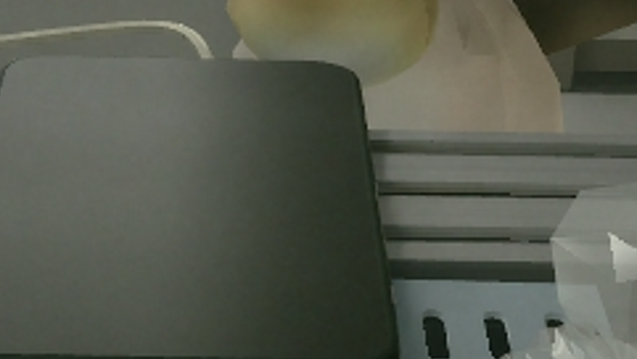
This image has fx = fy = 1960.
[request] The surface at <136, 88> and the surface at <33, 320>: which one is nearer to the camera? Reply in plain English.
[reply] Comparing the surface at <136, 88> with the surface at <33, 320>, the nearer to the camera is the surface at <33, 320>.
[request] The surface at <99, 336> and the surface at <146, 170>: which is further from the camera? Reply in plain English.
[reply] Measured from the camera, the farther of the surface at <99, 336> and the surface at <146, 170> is the surface at <146, 170>.
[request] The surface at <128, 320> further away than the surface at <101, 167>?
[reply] No.
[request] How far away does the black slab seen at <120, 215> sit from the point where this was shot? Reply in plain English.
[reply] Along the camera's viewing axis, the black slab seen at <120, 215> is 0.370 metres out.
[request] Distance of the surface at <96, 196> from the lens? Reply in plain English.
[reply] The depth of the surface at <96, 196> is 0.378 metres.
